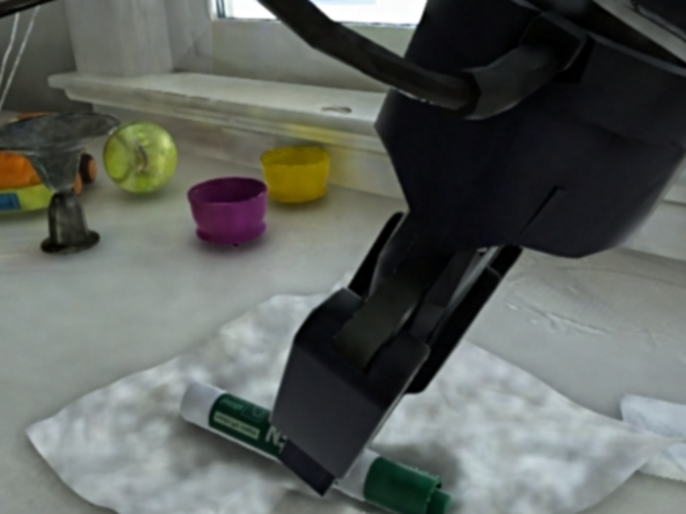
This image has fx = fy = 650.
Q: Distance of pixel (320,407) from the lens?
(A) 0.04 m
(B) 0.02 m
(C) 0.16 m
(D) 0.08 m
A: C
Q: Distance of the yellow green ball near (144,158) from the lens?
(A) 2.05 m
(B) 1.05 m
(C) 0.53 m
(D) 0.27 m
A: C
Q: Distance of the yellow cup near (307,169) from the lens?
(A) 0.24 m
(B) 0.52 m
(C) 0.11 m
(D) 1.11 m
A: B
